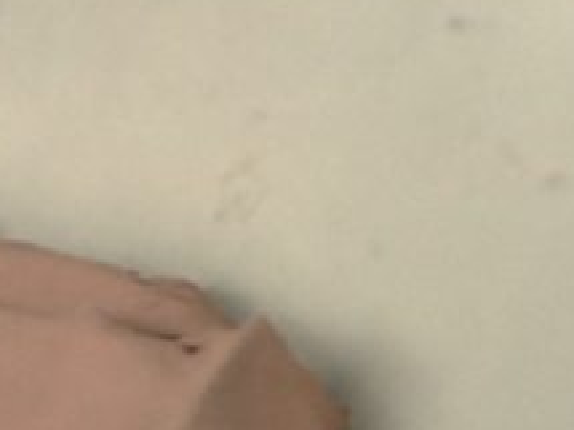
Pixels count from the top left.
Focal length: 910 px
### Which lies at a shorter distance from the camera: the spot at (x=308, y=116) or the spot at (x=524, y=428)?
the spot at (x=524, y=428)

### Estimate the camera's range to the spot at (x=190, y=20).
~17.7 cm

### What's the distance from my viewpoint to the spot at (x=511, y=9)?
~14.1 cm

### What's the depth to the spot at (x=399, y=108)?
~15.1 cm

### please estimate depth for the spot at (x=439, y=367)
~14.7 cm

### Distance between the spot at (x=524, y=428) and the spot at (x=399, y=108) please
~5.2 cm

